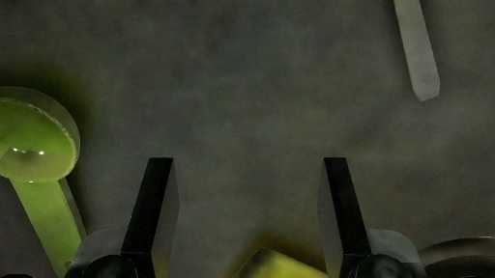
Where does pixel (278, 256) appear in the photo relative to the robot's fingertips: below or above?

Pixel (278, 256) appears below the robot's fingertips in the photo.

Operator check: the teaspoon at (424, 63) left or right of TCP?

Easy: right.

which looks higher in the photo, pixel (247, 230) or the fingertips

The fingertips are higher in the photo.

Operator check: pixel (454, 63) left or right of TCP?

Easy: right.

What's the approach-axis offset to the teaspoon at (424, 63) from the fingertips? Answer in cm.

3.5 cm forward.

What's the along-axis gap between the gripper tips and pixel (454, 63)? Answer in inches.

About 1.6 in along the axis.

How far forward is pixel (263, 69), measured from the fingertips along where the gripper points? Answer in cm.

4.1 cm more.

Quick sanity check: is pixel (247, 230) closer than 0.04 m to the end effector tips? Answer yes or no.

No.

